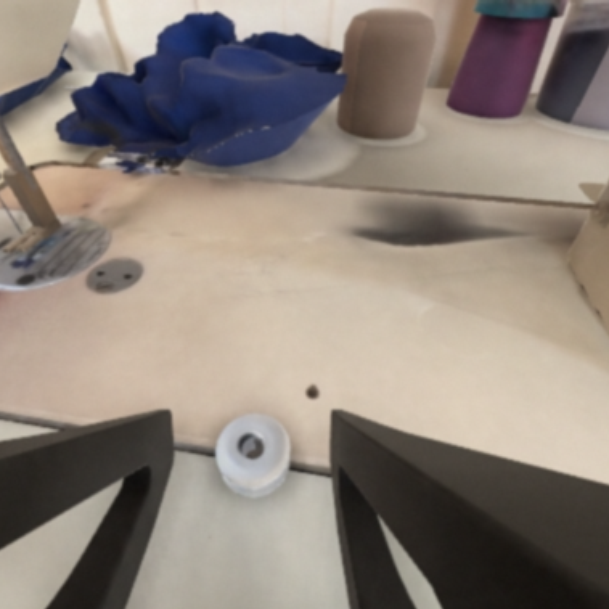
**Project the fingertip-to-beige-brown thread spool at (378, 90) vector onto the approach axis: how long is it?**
~19.7 cm

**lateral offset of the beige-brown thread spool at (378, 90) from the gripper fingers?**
7.3 cm to the right

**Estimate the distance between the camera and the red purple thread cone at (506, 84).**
~29.6 cm

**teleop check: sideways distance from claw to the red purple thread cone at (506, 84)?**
19.2 cm to the right

